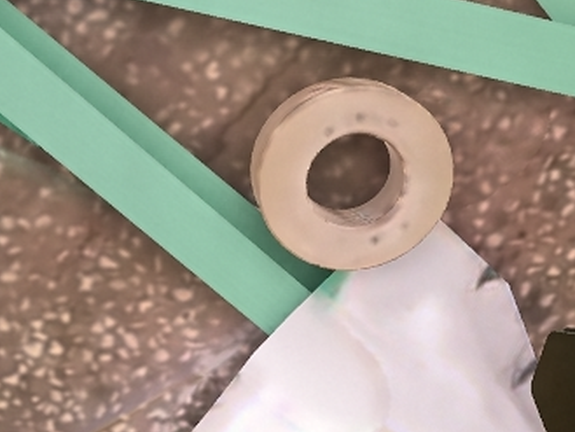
what depth is the surface at column 418, row 25 at
In cm, please.
Answer: 19.4 cm.
What's the range from the camera to the surface at column 161, row 214 (cm)?
Answer: 20.1 cm.
Estimate the distance between the camera and the surface at column 214, row 242. In cm, please.
Answer: 20.5 cm.
The green strip at column 65, row 140 closer than 30 cm to the lens?
Answer: Yes.
